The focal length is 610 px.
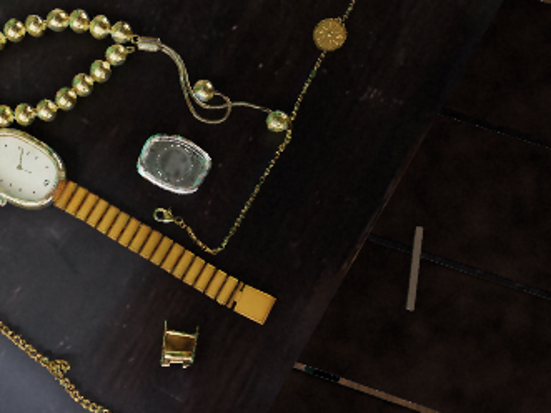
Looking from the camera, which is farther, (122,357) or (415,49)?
(415,49)

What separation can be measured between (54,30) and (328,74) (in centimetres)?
9.4

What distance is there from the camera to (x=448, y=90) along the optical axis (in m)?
0.215

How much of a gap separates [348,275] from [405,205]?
2.60 inches

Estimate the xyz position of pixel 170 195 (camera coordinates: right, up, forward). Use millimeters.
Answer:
(-35, 3, 198)

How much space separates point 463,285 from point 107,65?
1.106 feet

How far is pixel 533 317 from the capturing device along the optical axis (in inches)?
18.11

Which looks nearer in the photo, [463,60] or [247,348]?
[247,348]

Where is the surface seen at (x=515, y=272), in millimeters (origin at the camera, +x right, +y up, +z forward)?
(168, -49, 465)

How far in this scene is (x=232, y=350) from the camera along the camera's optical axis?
190 mm

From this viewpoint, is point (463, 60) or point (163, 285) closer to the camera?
point (163, 285)

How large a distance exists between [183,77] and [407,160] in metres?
0.078

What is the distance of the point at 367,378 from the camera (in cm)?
43.9

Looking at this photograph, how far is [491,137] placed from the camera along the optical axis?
0.484 meters

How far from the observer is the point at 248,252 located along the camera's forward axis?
19.7cm

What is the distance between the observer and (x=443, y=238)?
1.525 feet

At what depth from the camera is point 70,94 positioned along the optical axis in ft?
0.641
